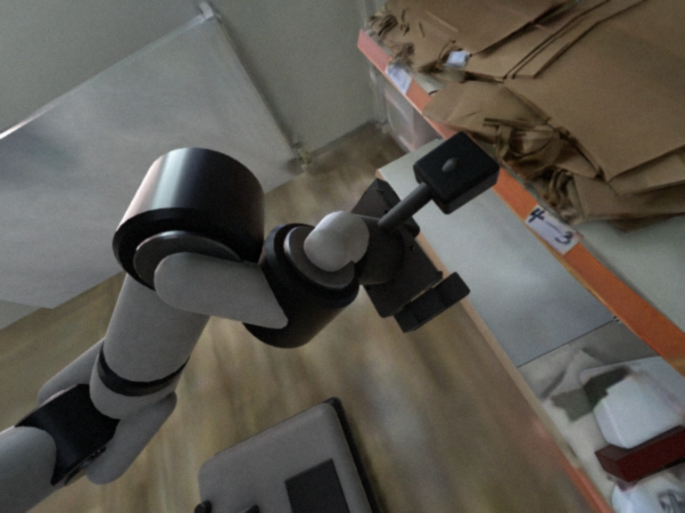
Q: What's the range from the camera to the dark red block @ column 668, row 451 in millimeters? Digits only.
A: 615
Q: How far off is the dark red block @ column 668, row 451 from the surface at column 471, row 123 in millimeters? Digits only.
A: 852
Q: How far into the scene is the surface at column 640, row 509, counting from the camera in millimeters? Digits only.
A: 607
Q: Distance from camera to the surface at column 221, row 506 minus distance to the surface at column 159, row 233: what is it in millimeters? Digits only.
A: 672
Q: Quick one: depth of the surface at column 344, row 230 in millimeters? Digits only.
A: 148
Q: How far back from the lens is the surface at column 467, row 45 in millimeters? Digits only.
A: 517
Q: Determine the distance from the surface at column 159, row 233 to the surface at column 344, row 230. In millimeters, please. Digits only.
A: 85
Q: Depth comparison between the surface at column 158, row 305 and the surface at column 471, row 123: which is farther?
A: surface at column 471, row 123
